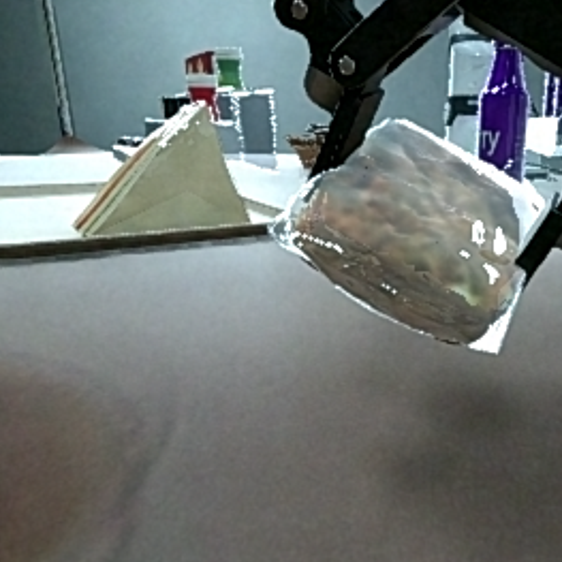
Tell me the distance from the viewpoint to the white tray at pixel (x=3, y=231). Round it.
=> 58 centimeters.
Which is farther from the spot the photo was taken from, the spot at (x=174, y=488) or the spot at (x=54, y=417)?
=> The spot at (x=54, y=417).
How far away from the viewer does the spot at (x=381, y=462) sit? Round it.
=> 18 centimeters.
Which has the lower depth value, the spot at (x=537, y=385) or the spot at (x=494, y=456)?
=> The spot at (x=494, y=456).
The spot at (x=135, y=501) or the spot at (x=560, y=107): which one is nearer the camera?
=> The spot at (x=135, y=501).
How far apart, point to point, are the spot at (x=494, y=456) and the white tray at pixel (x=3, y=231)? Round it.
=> 51 centimeters.
